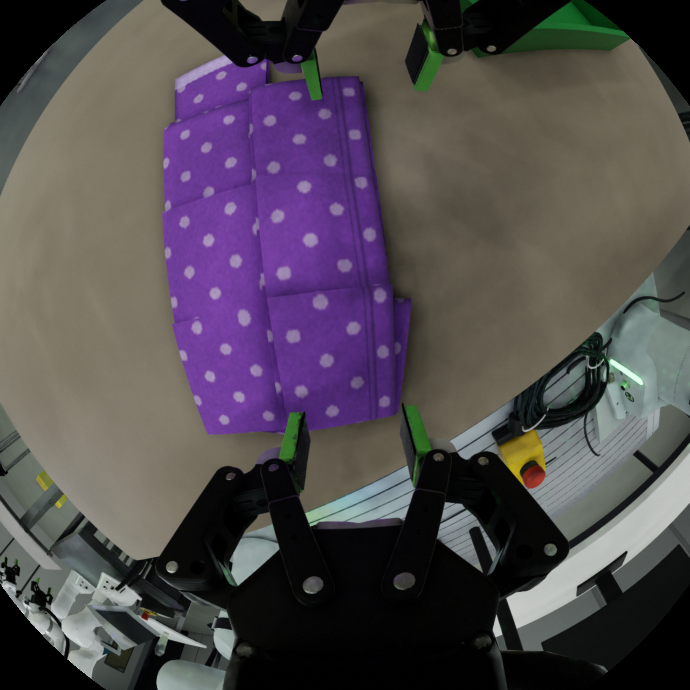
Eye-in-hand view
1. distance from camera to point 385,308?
roughly 0.173 m
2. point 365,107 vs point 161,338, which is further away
point 161,338
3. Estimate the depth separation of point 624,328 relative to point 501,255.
roughly 0.114 m
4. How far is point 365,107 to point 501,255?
roughly 0.146 m
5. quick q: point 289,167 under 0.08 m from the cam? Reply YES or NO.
NO
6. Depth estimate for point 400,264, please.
roughly 0.193 m
